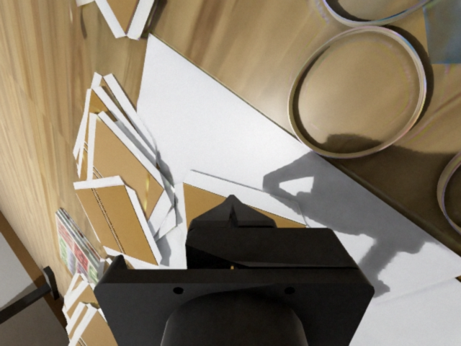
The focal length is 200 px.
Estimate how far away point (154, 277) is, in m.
0.071
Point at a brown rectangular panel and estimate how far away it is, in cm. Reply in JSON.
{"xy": [102, 130], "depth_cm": 29.8}
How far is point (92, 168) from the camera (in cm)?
37.4
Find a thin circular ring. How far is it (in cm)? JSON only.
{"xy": [344, 34], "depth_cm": 12.1}
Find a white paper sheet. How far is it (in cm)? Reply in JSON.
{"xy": [188, 137], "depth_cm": 22.9}
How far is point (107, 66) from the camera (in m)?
0.269
